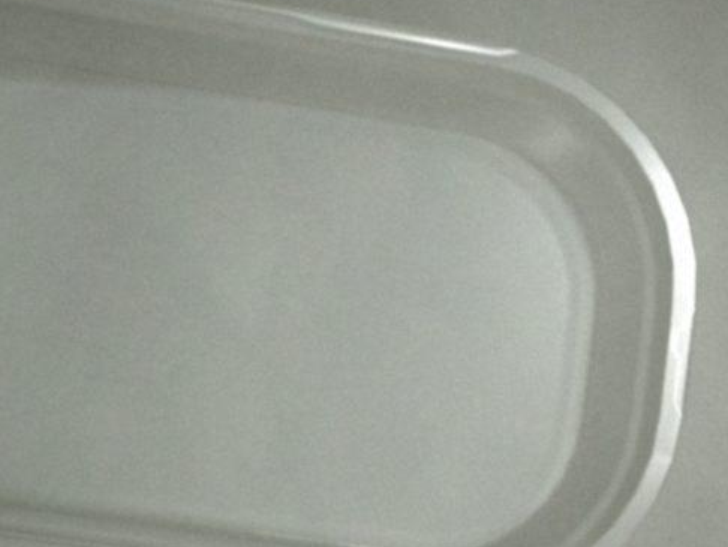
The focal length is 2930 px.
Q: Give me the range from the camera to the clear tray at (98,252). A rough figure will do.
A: 23 inches
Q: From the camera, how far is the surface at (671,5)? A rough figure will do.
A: 24 inches
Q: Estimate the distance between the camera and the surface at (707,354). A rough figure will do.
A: 24 inches
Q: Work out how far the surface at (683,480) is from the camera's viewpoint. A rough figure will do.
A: 24 inches
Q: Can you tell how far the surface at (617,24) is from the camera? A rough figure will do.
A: 24 inches
